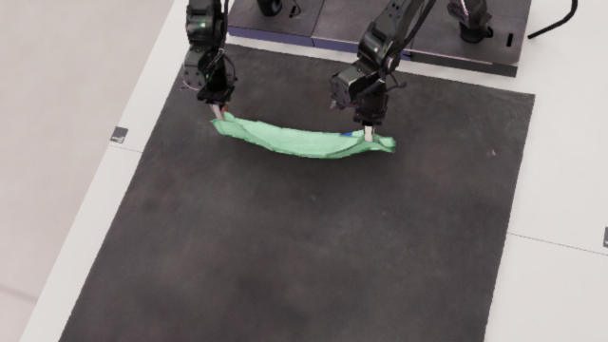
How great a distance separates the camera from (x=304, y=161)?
1588 millimetres

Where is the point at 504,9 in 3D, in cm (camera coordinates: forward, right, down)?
(158.8, 51.7, -41.7)

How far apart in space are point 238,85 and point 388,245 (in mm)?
622

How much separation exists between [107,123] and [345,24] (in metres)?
1.42

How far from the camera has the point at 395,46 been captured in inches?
49.30

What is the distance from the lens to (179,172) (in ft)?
5.43

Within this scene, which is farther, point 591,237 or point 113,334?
point 113,334

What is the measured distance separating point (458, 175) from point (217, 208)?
611 millimetres

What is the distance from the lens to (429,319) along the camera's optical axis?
1.37 metres

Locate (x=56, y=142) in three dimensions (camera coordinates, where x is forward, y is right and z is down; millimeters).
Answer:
(2716, -1089, -128)

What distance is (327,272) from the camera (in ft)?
4.80

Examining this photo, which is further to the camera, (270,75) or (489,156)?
(270,75)

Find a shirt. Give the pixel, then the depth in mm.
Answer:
[328,148], 1557 mm

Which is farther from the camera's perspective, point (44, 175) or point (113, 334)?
point (44, 175)

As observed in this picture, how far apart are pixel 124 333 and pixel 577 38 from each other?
1.35 metres

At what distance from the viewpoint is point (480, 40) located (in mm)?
1560

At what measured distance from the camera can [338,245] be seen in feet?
4.86

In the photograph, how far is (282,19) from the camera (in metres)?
1.73
